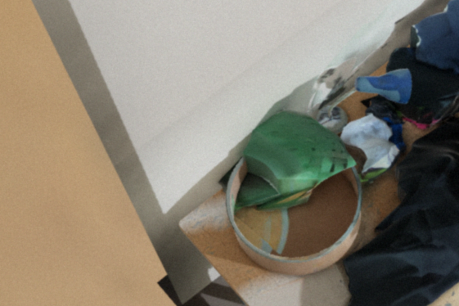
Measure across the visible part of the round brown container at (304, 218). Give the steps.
Actual size ≈ 43.3 cm
Edge pixels: (227, 212), (359, 223)
Apparent size = sqrt((359 - 227)^2 + (223 - 212)^2) = 132 px
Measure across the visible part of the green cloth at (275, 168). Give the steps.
Actual size ≈ 40.8 cm
Edge pixels: (235, 199), (328, 129)
Apparent size = sqrt((328 - 235)^2 + (199 - 129)^2) = 116 px
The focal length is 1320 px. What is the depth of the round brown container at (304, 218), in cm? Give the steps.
Distance from the camera = focal length * actual size / apparent size = 1320 * 43.3 / 132 = 433.0 cm
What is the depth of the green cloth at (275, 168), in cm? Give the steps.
Distance from the camera = focal length * actual size / apparent size = 1320 * 40.8 / 116 = 464.3 cm
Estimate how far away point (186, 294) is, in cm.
511.2
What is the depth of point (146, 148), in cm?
394.7
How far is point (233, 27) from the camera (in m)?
3.746
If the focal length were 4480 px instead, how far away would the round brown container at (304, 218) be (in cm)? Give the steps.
Distance from the camera = focal length * actual size / apparent size = 4480 * 43.3 / 132 = 1469.6 cm
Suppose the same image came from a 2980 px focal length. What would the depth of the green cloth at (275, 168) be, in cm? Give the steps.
Distance from the camera = focal length * actual size / apparent size = 2980 * 40.8 / 116 = 1048.1 cm
